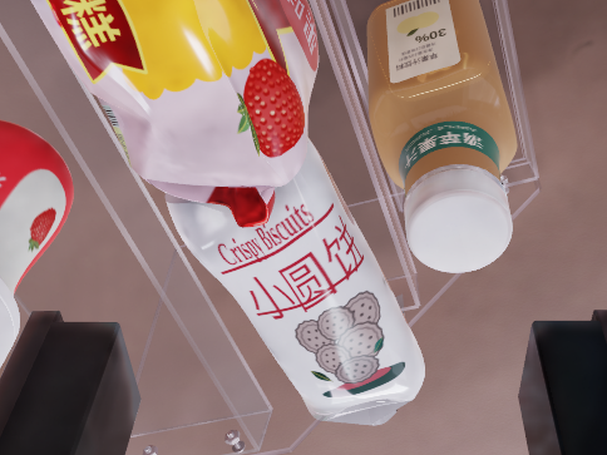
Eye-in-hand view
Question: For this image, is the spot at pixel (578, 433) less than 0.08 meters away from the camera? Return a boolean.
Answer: false

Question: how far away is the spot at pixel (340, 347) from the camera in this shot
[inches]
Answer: 12.0 inches from the camera.

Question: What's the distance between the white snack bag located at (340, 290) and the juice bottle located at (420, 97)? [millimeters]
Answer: Looks like 85 millimeters.

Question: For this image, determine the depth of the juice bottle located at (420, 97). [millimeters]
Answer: Around 305 millimeters.

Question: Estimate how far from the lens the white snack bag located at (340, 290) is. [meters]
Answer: Maybe 0.289 meters.

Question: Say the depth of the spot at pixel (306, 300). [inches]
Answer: Looks like 11.2 inches.

